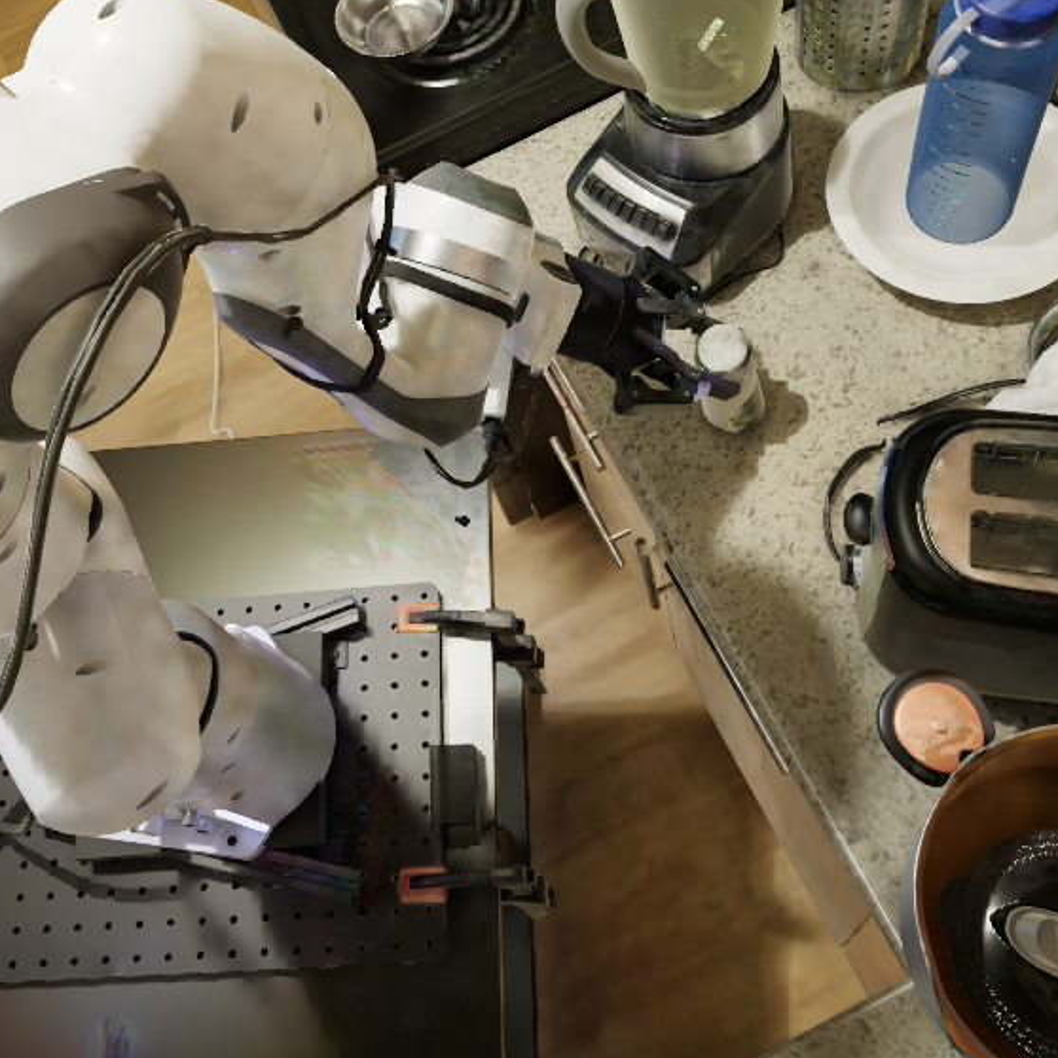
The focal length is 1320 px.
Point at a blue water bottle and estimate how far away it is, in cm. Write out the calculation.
Pixel: (983, 156)
Edges: (923, 100), (1038, 132)
Span in pixels = √((1038 − 923)² + (132 − 100)²) = 119 px
Physical span ≈ 9.0 cm
Distance from the camera = focal length × physical span / span in pixels = 1320 × 9.0 / 119 = 99.8 cm
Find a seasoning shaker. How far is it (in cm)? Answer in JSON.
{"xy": [746, 416], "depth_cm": 109.1}
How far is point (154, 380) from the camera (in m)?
2.329
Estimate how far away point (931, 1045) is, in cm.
89.4
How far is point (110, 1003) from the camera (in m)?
1.048
